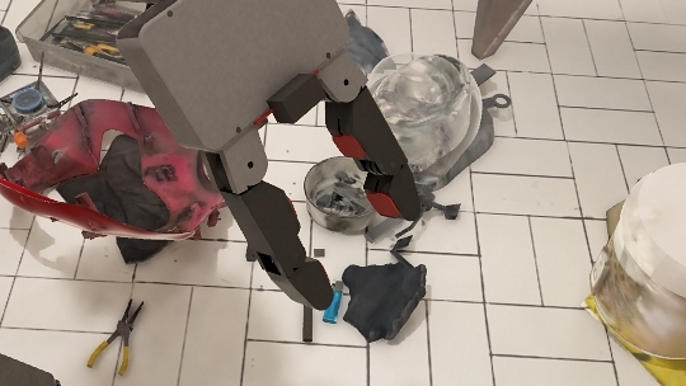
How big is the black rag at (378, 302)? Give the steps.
Real size: about 11.7 cm
Edge pixels: (348, 303), (418, 301)
Apparent size = sqrt((418 - 348)^2 + (303 - 301)^2) = 70 px
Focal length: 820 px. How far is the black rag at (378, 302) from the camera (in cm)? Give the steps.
Depth = focal length * real size / apparent size = 820 * 11.7 / 70 = 137.1 cm
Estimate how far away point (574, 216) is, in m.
1.520
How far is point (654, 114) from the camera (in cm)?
169.9
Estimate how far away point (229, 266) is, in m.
1.417
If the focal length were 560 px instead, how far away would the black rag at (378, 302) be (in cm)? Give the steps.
Depth = focal length * real size / apparent size = 560 * 11.7 / 70 = 93.6 cm
